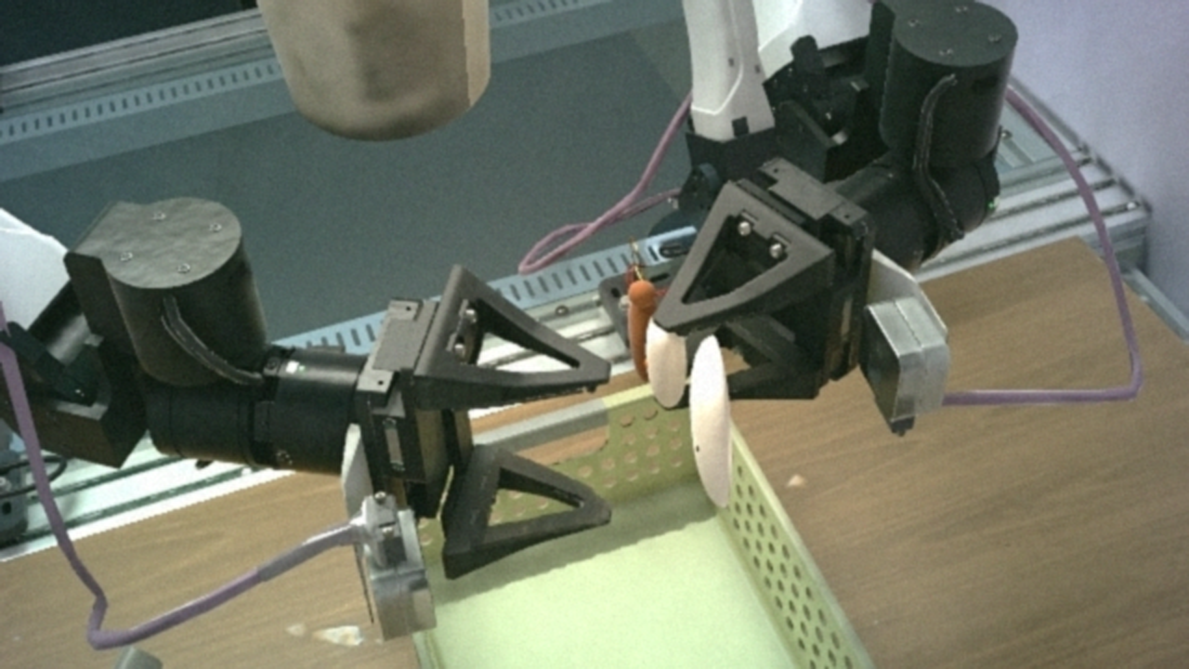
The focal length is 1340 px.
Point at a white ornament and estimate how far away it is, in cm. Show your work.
Location: (706, 430)
Endpoints: (705, 340), (716, 503)
Apparent size = √((716 − 705)² + (503 − 340)²) = 163 px
Real size ≈ 7.0 cm
Distance from the camera = focal length × real size ÷ apparent size = 1340 × 7.0 ÷ 163 = 57.5 cm
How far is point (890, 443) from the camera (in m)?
0.870
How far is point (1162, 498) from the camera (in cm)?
82.5
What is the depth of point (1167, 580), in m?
0.783
